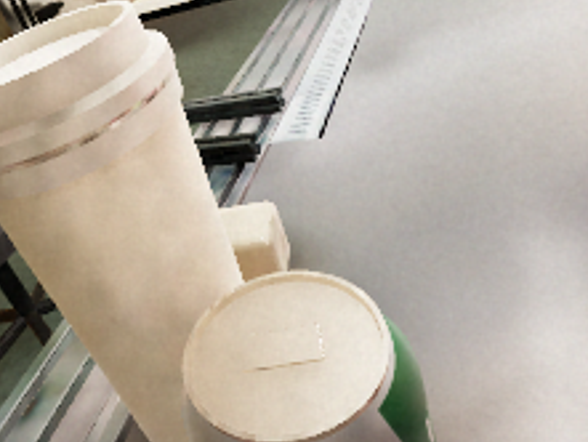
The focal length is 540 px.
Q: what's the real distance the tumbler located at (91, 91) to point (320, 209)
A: approx 10.0 in
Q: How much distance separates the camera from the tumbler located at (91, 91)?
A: 5.7 in, roughly.
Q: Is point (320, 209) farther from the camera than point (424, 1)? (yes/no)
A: no
